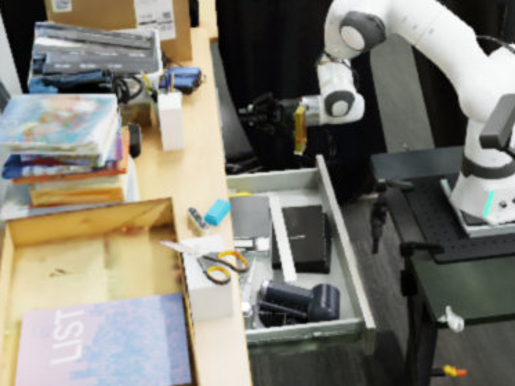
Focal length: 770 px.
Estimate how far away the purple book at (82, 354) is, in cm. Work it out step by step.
Physical size ≈ 29.6 cm
Edges: (18, 363), (186, 342)
Size in the image = sqrt((186 - 18)^2 + (363 - 342)^2) = 169 px
Distance = focal length * physical size / size in the image = 770 * 29.6 / 169 = 134.9 cm
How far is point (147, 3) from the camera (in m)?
2.159
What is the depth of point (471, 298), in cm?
169.0
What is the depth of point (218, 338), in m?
1.428
